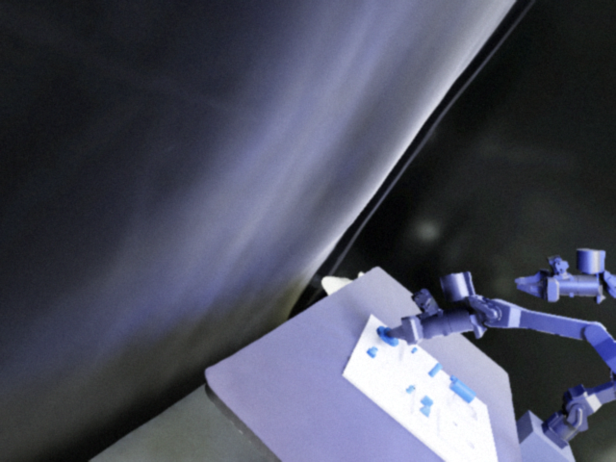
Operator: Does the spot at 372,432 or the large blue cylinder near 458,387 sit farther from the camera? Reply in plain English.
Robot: That would be the large blue cylinder near 458,387.
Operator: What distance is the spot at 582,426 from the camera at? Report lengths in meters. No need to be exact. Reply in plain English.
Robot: 1.24m or so.
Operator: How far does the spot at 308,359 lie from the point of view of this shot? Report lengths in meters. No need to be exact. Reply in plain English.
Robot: Roughly 0.85m from the viewpoint.
